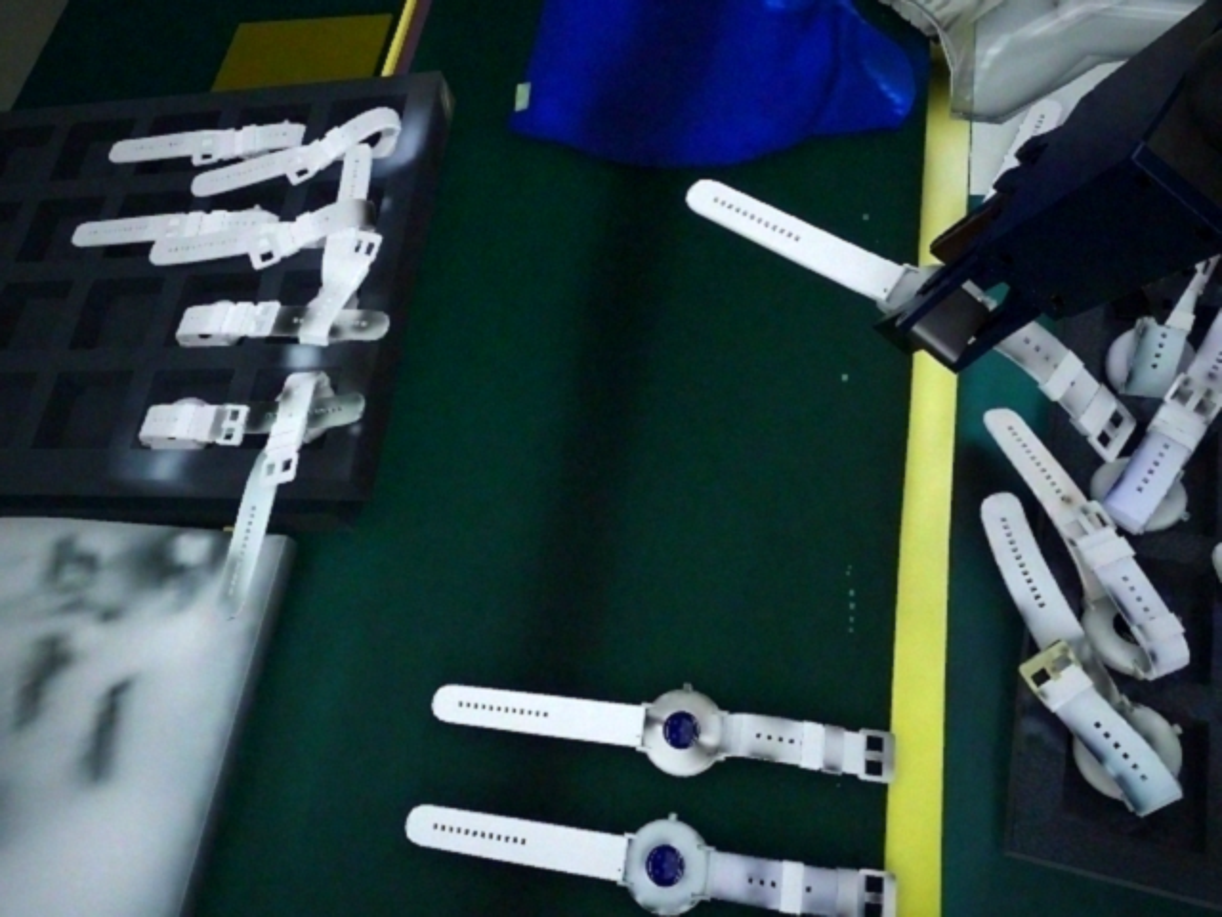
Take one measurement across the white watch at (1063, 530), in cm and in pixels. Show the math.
True size ~ 15.5 cm
Opposite edges: (983, 416), (1165, 673)
Size in the image = sqrt((1165 - 983)**2 + (673 - 416)**2) = 315 px
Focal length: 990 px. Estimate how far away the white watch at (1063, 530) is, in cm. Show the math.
Depth = focal length * true size / size in the image = 990 * 15.5 / 315 = 48.7 cm
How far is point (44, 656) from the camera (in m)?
0.630
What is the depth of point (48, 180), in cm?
75.9
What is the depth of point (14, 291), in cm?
72.8
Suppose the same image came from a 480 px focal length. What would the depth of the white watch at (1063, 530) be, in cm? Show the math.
Depth = focal length * true size / size in the image = 480 * 15.5 / 315 = 23.6 cm
